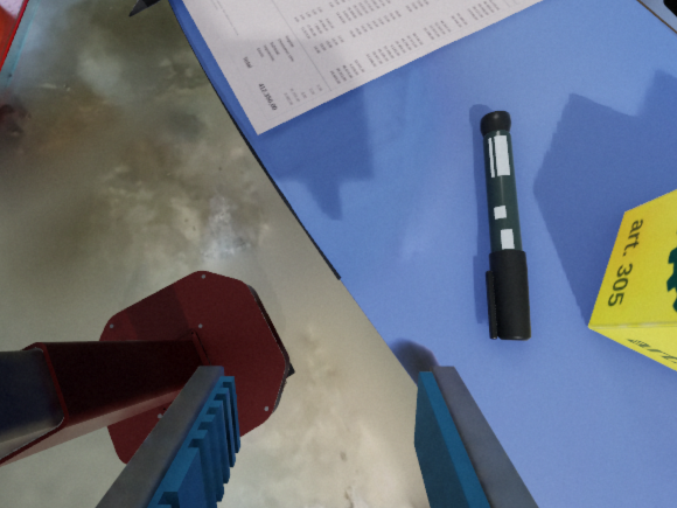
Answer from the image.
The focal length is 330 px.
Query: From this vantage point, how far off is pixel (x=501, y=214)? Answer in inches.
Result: 7
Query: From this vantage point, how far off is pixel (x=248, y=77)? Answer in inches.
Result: 9
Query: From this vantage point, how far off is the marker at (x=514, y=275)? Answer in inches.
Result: 7
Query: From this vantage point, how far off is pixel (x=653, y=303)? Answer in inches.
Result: 6
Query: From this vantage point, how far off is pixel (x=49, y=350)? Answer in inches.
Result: 20
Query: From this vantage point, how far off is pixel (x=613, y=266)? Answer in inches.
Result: 7
